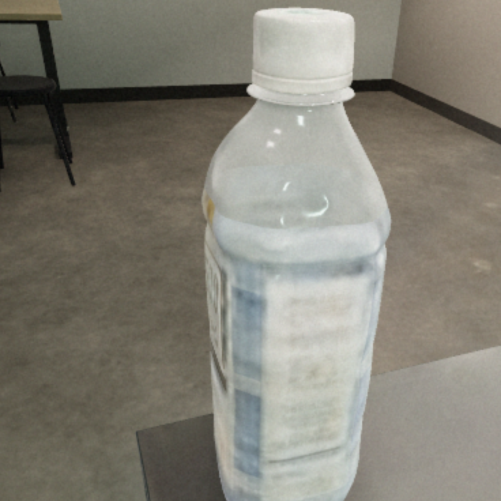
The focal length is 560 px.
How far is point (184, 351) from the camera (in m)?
1.711
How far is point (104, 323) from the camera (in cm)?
181.6
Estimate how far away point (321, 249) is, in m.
0.167
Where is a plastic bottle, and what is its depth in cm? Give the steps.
Location: (290, 452)
Edge pixels: (208, 309), (380, 300)
Span in pixels = sqrt((380 - 208)**2 + (309 - 300)**2) = 172 px
True span ~ 6.1 cm
Depth = focal length * true span / span in pixels = 560 * 6.1 / 172 = 19.9 cm
